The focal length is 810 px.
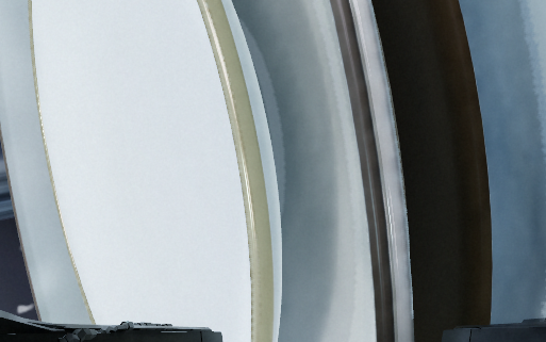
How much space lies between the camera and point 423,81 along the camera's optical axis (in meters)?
0.120

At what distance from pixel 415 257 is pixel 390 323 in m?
0.048

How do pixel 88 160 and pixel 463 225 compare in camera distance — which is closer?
pixel 463 225

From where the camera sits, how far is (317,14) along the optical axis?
0.458ft

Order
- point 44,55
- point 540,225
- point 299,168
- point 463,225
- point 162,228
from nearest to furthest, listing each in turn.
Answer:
point 463,225, point 540,225, point 299,168, point 162,228, point 44,55

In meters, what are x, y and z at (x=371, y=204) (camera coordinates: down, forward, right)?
(0.004, 0.086, 0.011)

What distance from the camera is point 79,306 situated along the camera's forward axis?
274 mm

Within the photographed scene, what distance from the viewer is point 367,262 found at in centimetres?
13.3

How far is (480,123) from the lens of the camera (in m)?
0.107

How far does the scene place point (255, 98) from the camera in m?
0.131

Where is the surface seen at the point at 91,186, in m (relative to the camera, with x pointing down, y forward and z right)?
(0.005, 0.245, -0.054)

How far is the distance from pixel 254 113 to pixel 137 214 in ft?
0.352

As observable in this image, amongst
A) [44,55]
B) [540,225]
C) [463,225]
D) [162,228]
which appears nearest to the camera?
[463,225]

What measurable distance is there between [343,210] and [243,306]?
35mm

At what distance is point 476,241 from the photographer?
0.363ft

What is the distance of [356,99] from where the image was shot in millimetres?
85

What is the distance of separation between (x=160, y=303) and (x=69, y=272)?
0.228 ft

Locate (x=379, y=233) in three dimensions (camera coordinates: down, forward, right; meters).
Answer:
(0.007, 0.086, 0.011)

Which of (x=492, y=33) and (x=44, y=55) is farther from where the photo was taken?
(x=44, y=55)

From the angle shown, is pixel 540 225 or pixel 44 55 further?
pixel 44 55

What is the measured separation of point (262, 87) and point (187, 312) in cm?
6.7

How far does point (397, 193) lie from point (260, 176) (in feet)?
0.145

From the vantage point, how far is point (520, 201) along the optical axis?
14.6 centimetres
